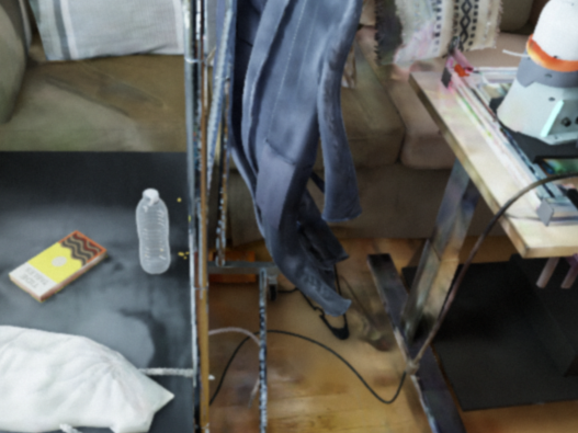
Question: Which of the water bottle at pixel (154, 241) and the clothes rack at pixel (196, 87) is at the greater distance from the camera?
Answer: the water bottle

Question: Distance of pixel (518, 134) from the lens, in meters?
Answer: 1.27 m

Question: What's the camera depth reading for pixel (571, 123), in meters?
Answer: 1.27 m

